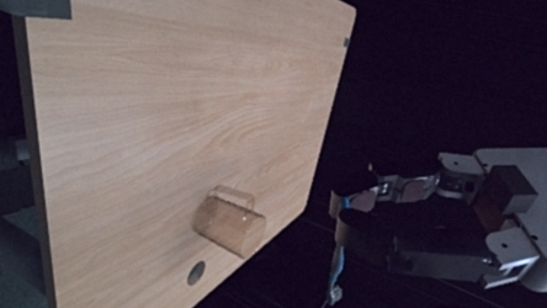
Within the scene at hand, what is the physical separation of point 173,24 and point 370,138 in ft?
5.167

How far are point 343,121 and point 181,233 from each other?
1546 millimetres

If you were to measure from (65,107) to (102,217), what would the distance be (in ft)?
0.442

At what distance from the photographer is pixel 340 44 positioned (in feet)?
2.965

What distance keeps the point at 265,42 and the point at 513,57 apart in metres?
1.554

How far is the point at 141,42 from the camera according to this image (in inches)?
15.01

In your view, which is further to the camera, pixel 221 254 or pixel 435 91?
pixel 435 91

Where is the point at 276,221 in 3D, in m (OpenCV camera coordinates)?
(0.012, 0.185, 0.921)

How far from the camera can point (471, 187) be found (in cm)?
35.6

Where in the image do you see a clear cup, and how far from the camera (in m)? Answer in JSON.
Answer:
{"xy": [245, 231], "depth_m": 0.518}

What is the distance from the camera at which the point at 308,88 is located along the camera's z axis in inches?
31.99

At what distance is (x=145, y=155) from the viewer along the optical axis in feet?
1.422

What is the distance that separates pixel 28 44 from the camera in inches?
11.50

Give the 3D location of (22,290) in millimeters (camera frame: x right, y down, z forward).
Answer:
(-758, 420, 1059)

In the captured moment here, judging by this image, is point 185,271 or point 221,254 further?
point 221,254

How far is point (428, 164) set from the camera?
35.5cm

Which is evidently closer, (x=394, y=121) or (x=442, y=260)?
(x=442, y=260)

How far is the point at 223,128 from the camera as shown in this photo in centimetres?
56.2
